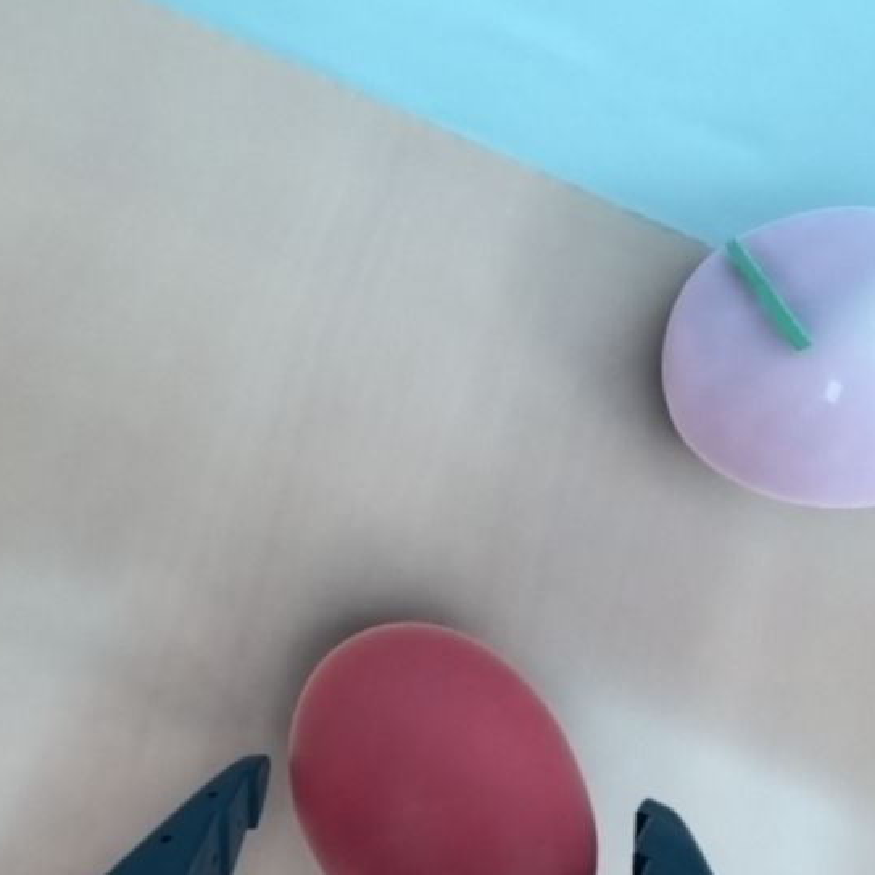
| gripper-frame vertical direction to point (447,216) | Up. |
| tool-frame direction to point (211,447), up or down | Up. |
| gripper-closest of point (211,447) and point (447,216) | Point (211,447). |
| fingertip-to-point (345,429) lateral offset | Left 2 millimetres. |
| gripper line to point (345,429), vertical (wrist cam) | Up 70 millimetres. |
